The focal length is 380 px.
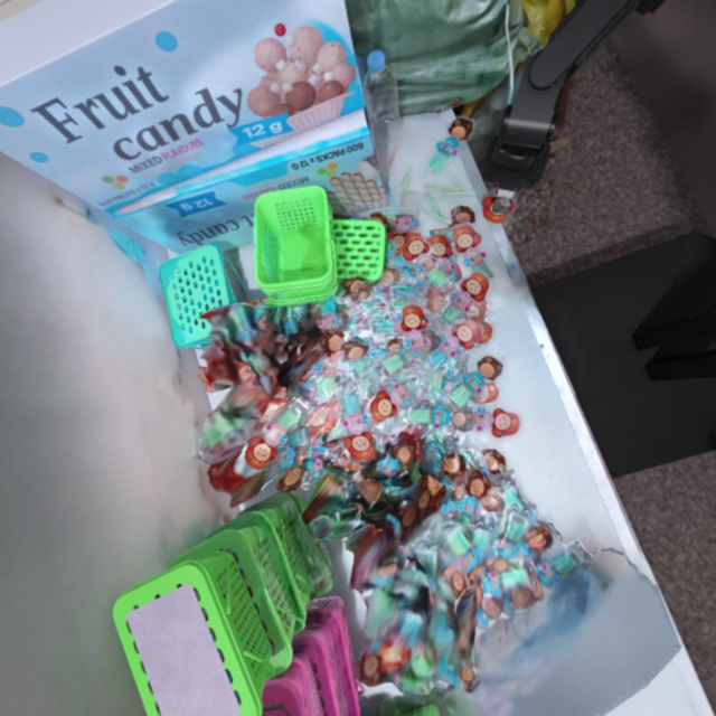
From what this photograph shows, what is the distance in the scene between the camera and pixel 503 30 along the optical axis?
697 millimetres

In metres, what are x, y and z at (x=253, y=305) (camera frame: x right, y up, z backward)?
(-0.212, 0.105, -0.763)

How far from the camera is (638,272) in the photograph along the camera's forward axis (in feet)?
3.705

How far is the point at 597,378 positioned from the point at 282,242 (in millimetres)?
981

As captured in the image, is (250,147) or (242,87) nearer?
(242,87)

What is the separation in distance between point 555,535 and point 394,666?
41.0 cm

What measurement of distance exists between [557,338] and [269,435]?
912 mm

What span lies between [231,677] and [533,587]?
572mm

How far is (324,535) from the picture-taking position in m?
0.704

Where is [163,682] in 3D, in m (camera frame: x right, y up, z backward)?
(-0.229, -0.383, -0.443)

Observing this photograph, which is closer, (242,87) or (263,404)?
(242,87)

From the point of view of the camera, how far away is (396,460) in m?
0.735

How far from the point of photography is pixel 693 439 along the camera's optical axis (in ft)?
3.492

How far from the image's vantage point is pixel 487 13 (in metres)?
0.651

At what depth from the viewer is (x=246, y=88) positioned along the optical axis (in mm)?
528

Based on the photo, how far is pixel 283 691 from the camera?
1.680 feet

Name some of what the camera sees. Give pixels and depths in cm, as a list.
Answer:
- empty green basket (311, 246): 78.2 cm
- translucent sheet (613, 632): 66.7 cm
- turquoise perforated tray (198, 333): 79.0 cm

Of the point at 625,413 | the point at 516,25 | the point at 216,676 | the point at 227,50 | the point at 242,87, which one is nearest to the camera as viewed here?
the point at 216,676
